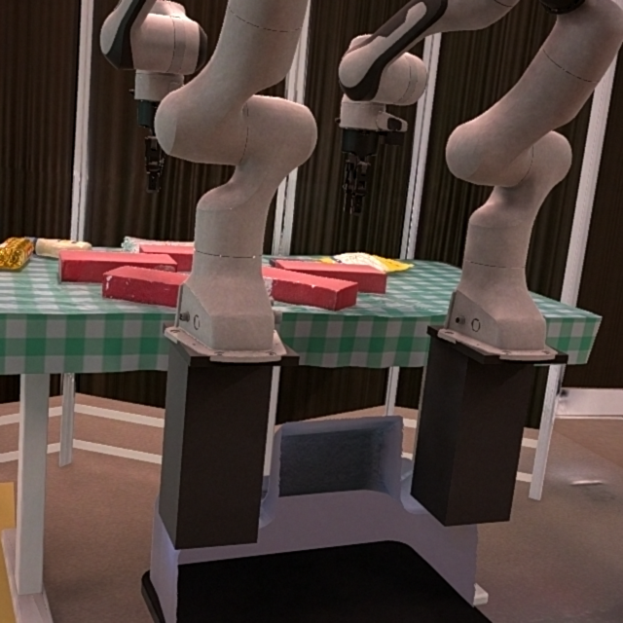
**Would you say the spot at [118, 238] or the golden snack pack @ [16, 252] is farther from the camera? Answer in a sentence.**
The spot at [118, 238], it's more distant.

**how far away is the spot at [53, 218] from the camera in this shot
Roughly is fine. Answer in a sentence.**
It's 2.5m away.

**Which is closer to the camera if you compare the spot at [315, 223] and the spot at [486, 150]? Answer in a sentence.**
The spot at [486, 150] is nearer.

**How far from the camera would you say the spot at [196, 188] is? Roughly is fine. Tell me briefly.**
Depth: 2.5m.

